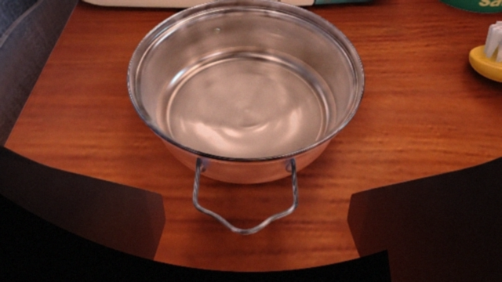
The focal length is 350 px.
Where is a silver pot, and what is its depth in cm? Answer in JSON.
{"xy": [233, 116], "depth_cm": 17.0}
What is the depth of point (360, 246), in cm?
10.5
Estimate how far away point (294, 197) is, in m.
0.12
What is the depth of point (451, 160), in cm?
15.8
